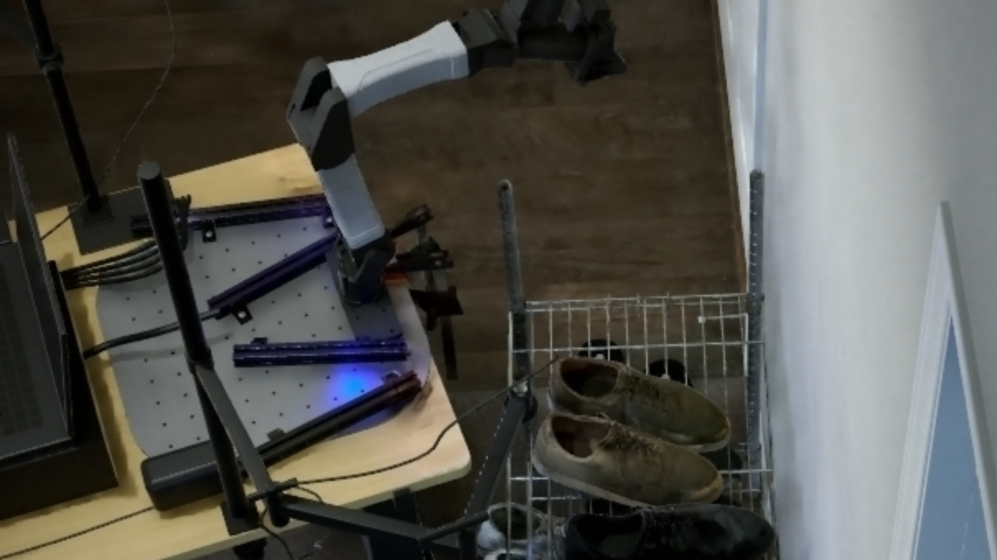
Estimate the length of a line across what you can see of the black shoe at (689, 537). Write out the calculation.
Actual size ≈ 32.2 cm
Edges: (555, 541), (776, 536)
Size in the image = sqrt((776 - 555)^2 + (541 - 536)^2) = 221 px
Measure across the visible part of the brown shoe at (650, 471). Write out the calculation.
Actual size ≈ 28.4 cm
Edges: (538, 434), (719, 494)
Size in the image = sqrt((719 - 538)^2 + (494 - 434)^2) = 191 px
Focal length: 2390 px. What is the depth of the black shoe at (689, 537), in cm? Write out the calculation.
Depth = focal length * actual size / size in the image = 2390 * 32.2 / 221 = 348.2 cm
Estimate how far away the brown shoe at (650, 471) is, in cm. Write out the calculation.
Depth = focal length * actual size / size in the image = 2390 * 28.4 / 191 = 355.4 cm
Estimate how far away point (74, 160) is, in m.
3.56
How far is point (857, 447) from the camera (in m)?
2.74
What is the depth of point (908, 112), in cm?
215.3
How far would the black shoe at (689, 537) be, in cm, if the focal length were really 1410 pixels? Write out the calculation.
Depth = focal length * actual size / size in the image = 1410 * 32.2 / 221 = 205.4 cm
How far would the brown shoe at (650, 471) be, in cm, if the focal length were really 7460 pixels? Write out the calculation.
Depth = focal length * actual size / size in the image = 7460 * 28.4 / 191 = 1109.2 cm
